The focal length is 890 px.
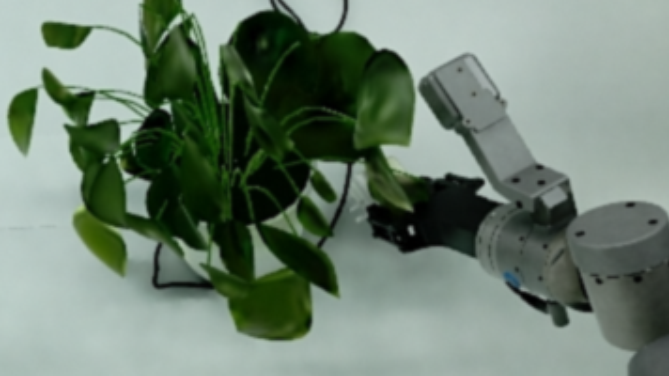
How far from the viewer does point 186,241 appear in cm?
65.3

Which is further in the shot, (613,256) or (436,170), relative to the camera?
(436,170)

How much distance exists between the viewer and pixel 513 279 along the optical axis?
650mm

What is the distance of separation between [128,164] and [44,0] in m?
0.378

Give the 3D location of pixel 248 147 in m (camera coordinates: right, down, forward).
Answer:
(-0.072, -0.034, 0.746)

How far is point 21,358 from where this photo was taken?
77.3cm

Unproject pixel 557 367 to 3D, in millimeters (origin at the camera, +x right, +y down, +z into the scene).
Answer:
(185, 152, 810)

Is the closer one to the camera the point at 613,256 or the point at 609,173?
the point at 613,256

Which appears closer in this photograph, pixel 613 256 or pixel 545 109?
pixel 613 256

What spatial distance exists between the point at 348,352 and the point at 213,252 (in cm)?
15.0

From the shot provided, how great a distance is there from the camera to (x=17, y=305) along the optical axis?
31.47 inches

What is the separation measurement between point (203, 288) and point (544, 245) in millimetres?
332

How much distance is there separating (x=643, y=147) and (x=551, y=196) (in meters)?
0.366

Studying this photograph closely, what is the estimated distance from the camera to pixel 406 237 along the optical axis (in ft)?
2.483

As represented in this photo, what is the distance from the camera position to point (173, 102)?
0.628m

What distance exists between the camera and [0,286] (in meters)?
0.808

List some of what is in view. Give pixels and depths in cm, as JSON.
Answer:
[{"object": "green potted plant", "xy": [247, 220], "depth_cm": 72.1}]

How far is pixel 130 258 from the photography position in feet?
2.737
